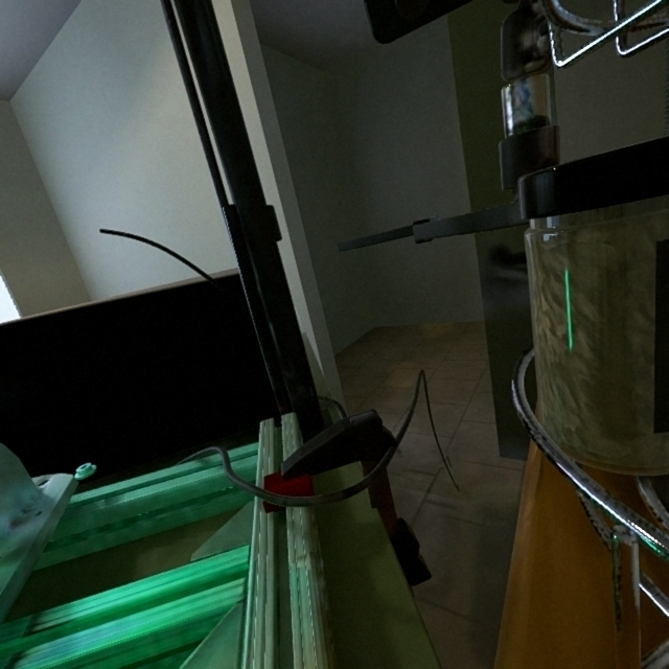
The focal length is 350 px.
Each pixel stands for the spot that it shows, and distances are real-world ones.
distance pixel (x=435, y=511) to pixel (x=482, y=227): 122.7 cm
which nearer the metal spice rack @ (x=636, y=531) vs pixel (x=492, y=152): the metal spice rack @ (x=636, y=531)
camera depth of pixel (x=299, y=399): 38.0 cm
